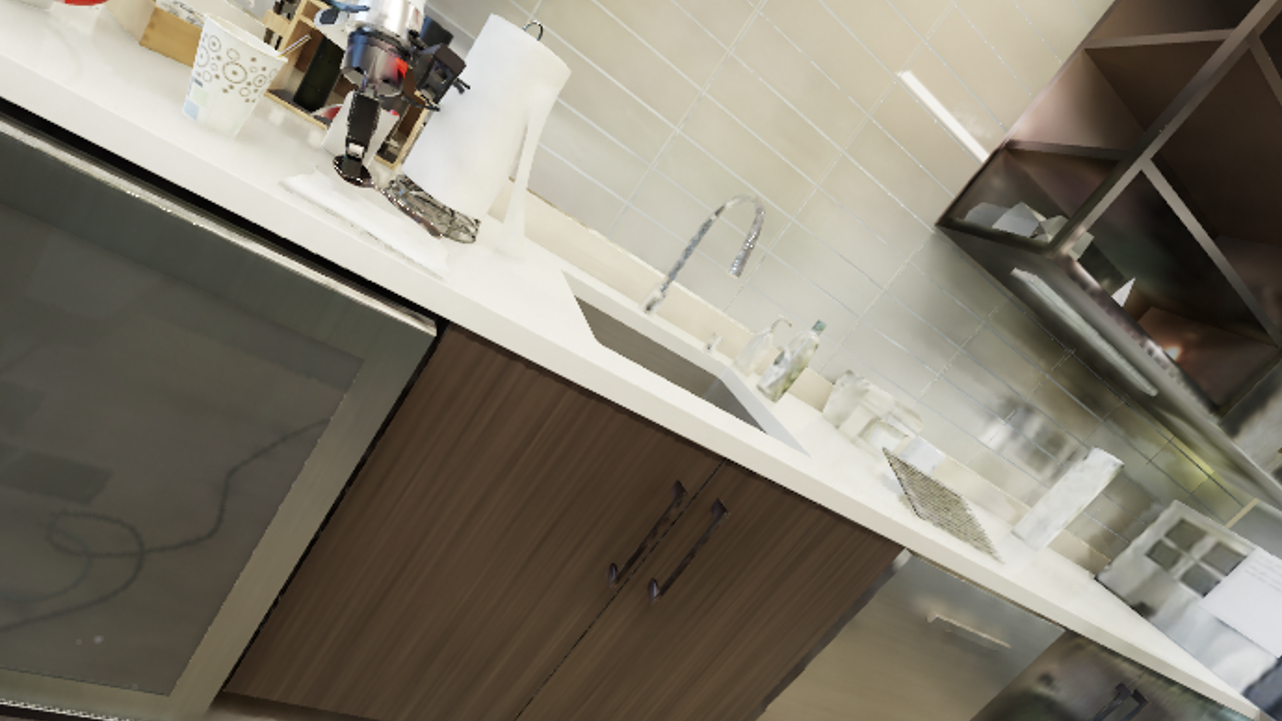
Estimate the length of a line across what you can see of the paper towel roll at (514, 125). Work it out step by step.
Physical size ≈ 27.7 cm
Edge pixels: (463, 213), (556, 55)
Apparent size = √((556 - 463)² + (213 - 55)²) = 183 px
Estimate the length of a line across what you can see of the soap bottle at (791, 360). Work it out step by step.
Physical size ≈ 22.5 cm
Edge pixels: (765, 395), (822, 321)
Apparent size = √((822 - 765)² + (395 - 321)²) = 93 px
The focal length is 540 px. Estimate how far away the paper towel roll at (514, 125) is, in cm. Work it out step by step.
Depth = focal length · physical size / apparent size = 540 · 27.7 / 183 = 81.7 cm
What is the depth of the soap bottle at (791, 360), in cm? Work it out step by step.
Depth = focal length · physical size / apparent size = 540 · 22.5 / 93 = 130.6 cm
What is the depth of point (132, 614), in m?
0.696
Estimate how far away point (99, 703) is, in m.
0.736
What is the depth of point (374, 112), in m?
0.645
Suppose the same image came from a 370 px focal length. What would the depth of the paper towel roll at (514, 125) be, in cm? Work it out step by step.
Depth = focal length · physical size / apparent size = 370 · 27.7 / 183 = 56.0 cm
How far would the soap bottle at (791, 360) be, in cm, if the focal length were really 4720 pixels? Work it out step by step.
Depth = focal length · physical size / apparent size = 4720 · 22.5 / 93 = 1141.9 cm
